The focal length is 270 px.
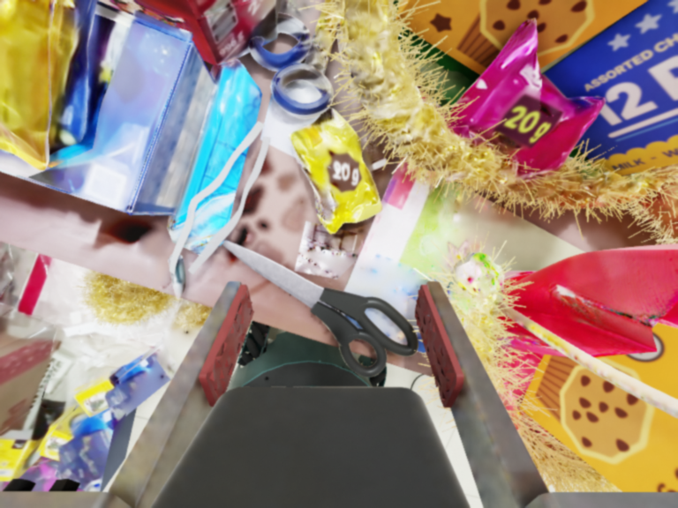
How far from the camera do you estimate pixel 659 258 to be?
0.327 feet

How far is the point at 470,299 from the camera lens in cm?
17.3

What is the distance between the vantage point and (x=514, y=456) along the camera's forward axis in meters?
0.059

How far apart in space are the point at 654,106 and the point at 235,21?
241 millimetres

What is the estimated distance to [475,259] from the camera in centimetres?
17.6

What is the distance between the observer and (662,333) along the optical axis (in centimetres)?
13.7

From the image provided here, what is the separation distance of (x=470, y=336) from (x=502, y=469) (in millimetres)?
131

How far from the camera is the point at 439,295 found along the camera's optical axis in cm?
10.1

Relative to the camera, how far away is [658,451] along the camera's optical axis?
0.127 metres

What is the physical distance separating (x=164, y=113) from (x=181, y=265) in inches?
4.15

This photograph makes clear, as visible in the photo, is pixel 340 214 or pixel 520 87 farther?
pixel 340 214

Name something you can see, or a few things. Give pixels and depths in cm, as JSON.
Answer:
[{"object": "blue pack", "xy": [244, 99], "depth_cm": 19.8}, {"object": "blue rings", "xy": [287, 62], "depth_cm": 19.4}, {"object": "yellow wrapped sweet", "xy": [340, 190], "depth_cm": 19.8}, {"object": "black handled scissors", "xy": [294, 285], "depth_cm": 21.9}, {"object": "gold tinsel strip", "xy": [473, 309], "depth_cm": 17.3}, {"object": "gold tinsel decoration", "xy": [393, 84], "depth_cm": 15.1}]

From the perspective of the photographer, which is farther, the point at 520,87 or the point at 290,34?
the point at 290,34

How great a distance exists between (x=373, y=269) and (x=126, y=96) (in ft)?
0.625

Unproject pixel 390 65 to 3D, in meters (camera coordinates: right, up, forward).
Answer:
(0.028, 0.102, 0.149)

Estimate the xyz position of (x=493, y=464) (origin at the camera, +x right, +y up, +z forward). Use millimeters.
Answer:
(34, -47, 61)

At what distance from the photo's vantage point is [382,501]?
0.019 m

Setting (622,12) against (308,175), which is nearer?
(622,12)
